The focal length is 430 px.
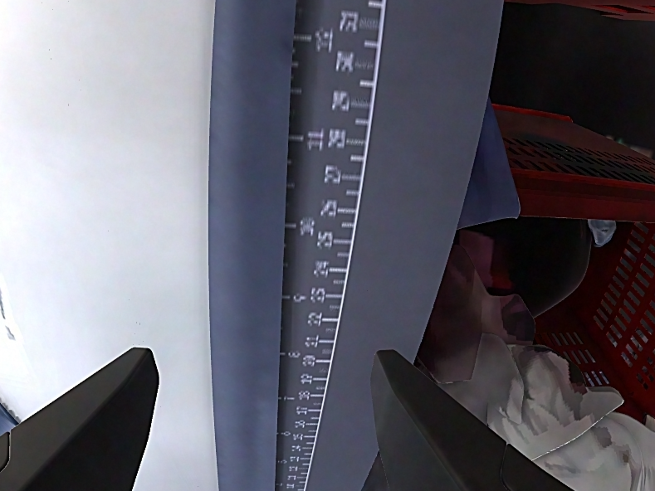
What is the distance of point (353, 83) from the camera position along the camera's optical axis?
100 mm

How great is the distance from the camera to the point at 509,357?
0.47 meters

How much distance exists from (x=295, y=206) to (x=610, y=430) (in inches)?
18.81

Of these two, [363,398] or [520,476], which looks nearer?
[520,476]

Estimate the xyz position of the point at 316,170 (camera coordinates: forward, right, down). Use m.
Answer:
(0.112, -0.003, -0.020)

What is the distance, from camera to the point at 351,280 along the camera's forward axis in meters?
0.13

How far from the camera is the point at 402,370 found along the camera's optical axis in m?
0.08

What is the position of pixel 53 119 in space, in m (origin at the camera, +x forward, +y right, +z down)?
(0.095, -0.072, -0.033)

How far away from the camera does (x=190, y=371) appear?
14.8 centimetres

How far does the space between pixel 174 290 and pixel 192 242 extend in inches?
0.76

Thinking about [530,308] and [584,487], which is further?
[530,308]

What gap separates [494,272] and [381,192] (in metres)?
0.55

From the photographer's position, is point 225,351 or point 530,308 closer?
point 225,351

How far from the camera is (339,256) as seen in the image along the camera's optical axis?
127 mm

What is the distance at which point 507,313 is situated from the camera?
0.55m

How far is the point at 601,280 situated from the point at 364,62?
3.026 feet

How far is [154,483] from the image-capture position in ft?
0.64
